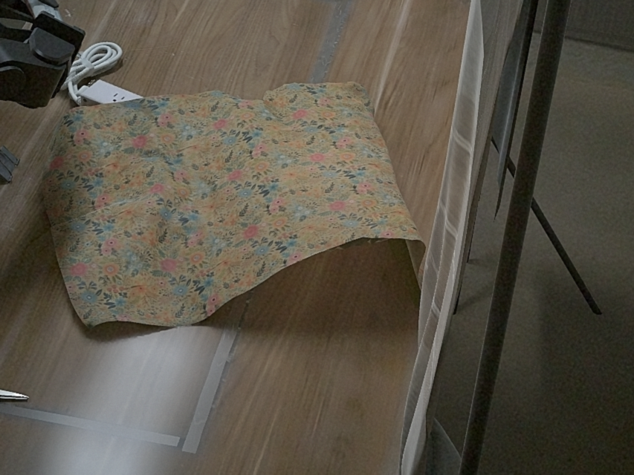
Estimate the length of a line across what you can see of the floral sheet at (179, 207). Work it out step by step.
Physical size ~ 47.6 cm
Endpoints: (49, 218), (399, 191)
Size in the image = sqrt((399 - 49)**2 + (218 - 191)**2) = 351 px
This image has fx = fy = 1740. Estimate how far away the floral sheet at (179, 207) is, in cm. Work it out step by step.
Distance = focal length * physical size / size in the image = 1740 * 47.6 / 351 = 236.0 cm
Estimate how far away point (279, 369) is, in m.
2.180
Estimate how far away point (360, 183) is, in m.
2.322
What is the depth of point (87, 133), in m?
2.441
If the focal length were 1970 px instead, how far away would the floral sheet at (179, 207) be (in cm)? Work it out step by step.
Distance = focal length * physical size / size in the image = 1970 * 47.6 / 351 = 267.2 cm
